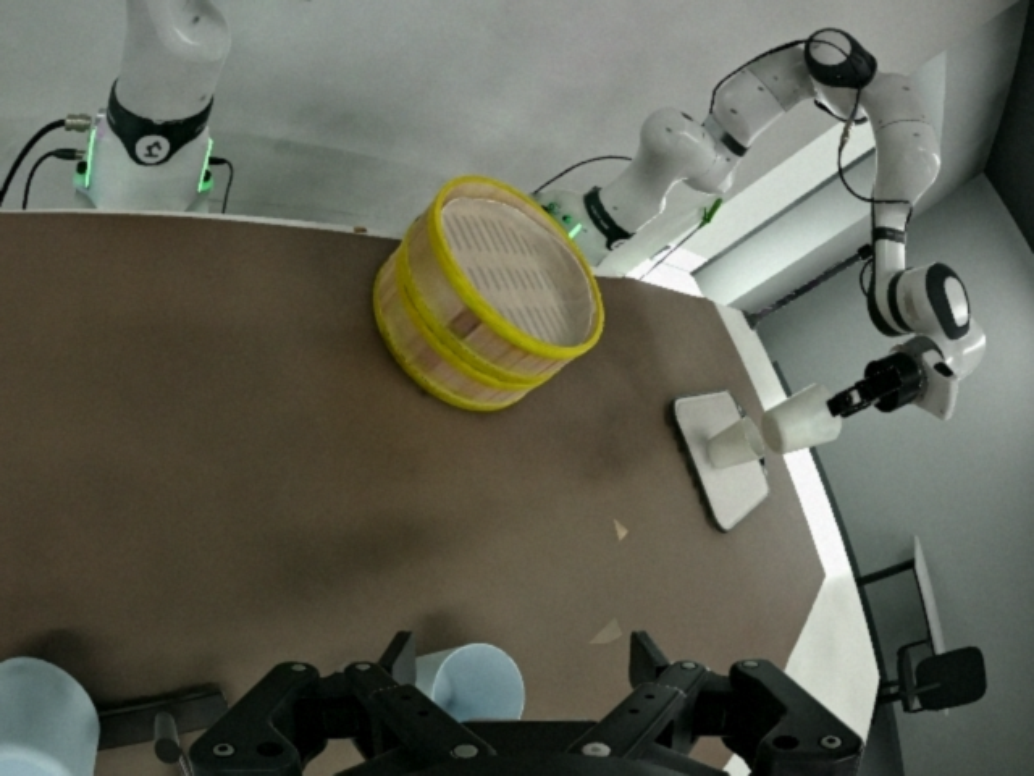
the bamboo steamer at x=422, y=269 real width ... 7.7 in
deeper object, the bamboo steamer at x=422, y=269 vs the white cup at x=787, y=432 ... the white cup
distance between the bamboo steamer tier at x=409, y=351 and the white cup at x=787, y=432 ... 16.8 in
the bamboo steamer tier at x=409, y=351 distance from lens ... 18.3 in
